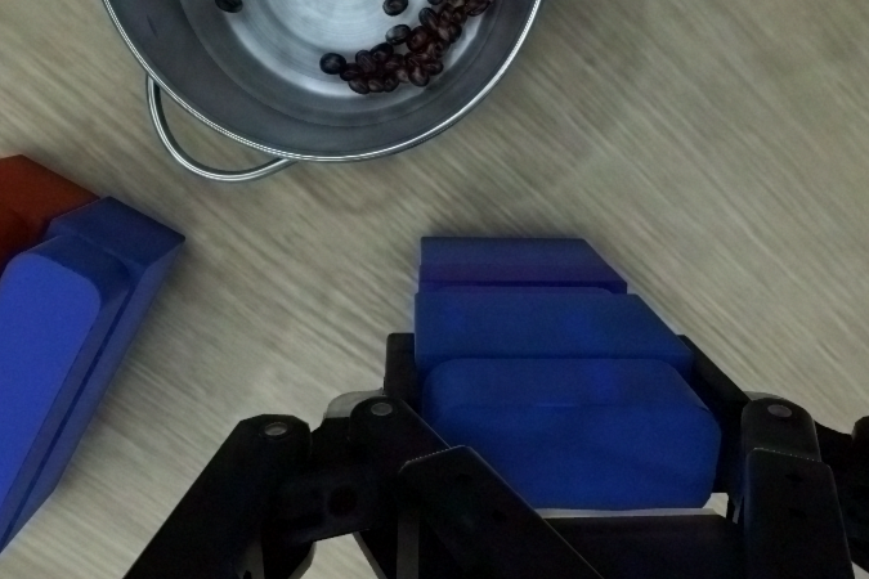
**Question:** Relative to the hand, does the metal pot at column 168, row 9 fall on the left or right?
**Answer:** left

**Question:** What does the arm have to do, in the gripper's frame, to bring its fingertips to the blue block at column 61, row 301? Roughly is fine.
**Answer:** left by 0.13 metres, up by 0.01 metres and forward by 0.02 metres

**Question:** Along the gripper's pointing direction, would the metal pot at column 168, row 9 lie beyond a 0.11 metres advance? Write 1 for yes and 0 for no.
**Answer:** 0

